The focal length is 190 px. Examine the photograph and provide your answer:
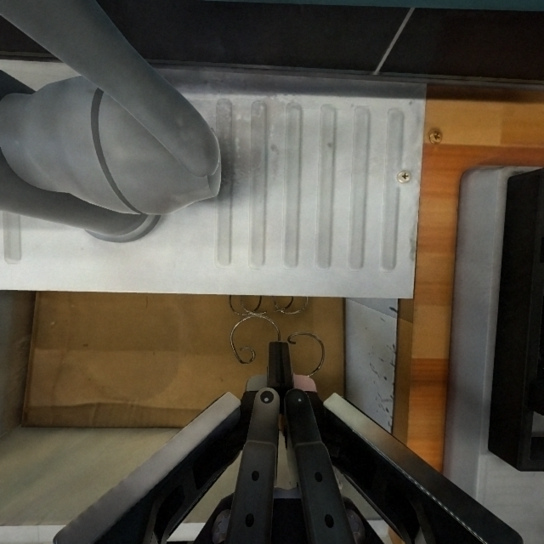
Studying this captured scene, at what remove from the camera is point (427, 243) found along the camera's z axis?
0.11m

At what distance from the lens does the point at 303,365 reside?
193 mm

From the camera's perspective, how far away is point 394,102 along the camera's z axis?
0.337 ft

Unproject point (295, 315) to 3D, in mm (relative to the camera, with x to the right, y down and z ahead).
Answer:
(24, 45, 197)

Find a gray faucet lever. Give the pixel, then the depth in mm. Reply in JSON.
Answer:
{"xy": [110, 121], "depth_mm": 41}

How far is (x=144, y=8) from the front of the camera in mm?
75

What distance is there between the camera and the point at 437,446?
0.367 ft

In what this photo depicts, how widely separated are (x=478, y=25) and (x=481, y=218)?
7.9 cm

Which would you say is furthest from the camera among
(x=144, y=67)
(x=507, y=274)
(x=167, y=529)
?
(x=507, y=274)

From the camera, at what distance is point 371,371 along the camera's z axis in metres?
0.15

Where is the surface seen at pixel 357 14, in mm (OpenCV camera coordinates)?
(34, -101, 75)

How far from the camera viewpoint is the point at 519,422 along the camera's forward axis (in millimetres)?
86

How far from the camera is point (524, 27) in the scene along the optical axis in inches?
3.07

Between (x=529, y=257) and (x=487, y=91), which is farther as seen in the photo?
(x=487, y=91)

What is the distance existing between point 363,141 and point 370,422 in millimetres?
136

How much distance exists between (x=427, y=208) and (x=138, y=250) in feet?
0.52

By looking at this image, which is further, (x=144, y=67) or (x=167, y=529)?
(x=167, y=529)

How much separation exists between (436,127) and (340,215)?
0.234 feet
